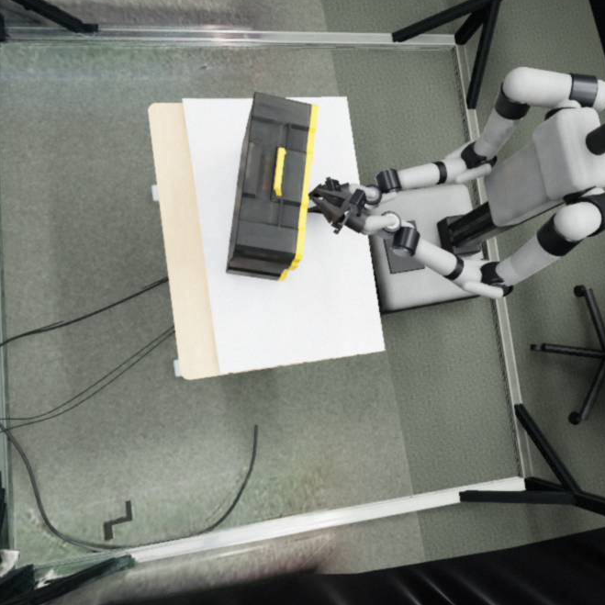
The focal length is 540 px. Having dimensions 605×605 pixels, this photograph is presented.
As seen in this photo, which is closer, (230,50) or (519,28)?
(230,50)

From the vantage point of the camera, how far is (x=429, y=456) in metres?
2.276

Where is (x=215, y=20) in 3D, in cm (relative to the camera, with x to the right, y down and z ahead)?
(-36.8, -119.0, 233.1)

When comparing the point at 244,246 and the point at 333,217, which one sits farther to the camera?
the point at 333,217

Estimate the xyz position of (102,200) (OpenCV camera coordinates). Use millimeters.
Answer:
(-772, -393, 2135)

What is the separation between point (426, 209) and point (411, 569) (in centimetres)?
144.6

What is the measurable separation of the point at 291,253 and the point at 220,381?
101.4cm

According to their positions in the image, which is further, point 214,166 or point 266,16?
point 266,16

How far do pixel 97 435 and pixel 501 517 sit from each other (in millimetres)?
1698

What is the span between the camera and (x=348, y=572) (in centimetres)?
214.2

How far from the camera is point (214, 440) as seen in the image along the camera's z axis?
2.103m

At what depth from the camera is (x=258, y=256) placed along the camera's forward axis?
50.74 inches

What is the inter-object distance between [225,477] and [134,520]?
1.167 ft

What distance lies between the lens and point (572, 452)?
242.1cm

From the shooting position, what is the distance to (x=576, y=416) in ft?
7.860

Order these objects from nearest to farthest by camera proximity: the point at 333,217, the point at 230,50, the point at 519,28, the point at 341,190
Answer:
1. the point at 333,217
2. the point at 341,190
3. the point at 230,50
4. the point at 519,28

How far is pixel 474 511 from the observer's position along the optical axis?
228.5 cm

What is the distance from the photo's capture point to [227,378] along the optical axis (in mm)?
2144

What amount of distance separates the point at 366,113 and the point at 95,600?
2.215 metres

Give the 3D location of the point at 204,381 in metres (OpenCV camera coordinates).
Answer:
(-0.382, 0.307, 2.124)

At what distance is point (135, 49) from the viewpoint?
88.27 inches

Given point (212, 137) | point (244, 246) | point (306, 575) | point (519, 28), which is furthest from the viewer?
point (519, 28)

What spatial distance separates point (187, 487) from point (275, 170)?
4.386 ft
